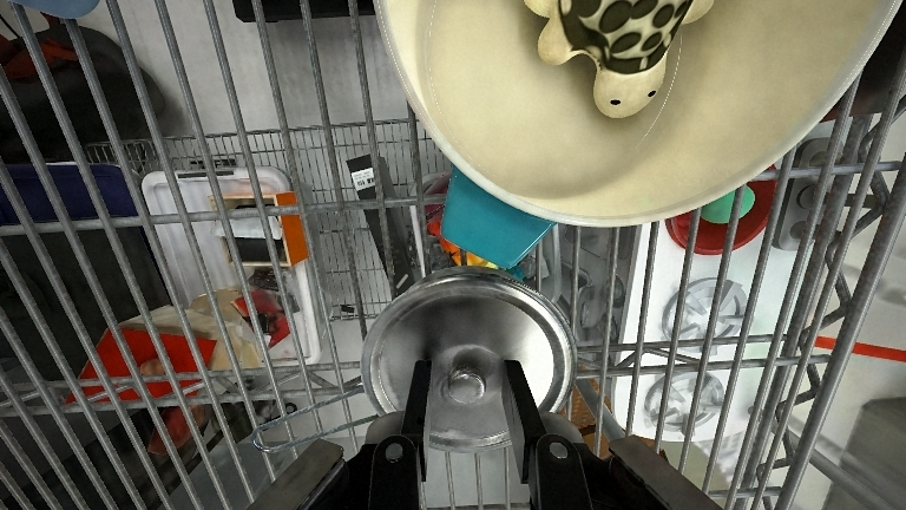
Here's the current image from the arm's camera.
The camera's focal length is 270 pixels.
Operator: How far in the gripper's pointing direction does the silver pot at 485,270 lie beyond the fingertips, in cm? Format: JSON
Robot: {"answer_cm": 1.8}
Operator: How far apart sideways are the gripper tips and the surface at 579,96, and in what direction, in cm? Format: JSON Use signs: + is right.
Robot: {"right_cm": 4.9}
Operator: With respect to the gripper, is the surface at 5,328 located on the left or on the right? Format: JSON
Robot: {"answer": "left"}
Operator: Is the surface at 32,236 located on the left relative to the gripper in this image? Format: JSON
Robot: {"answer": true}
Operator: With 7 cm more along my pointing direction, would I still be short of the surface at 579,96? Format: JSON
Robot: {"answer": false}
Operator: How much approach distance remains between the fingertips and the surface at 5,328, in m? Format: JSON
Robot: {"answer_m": 0.031}
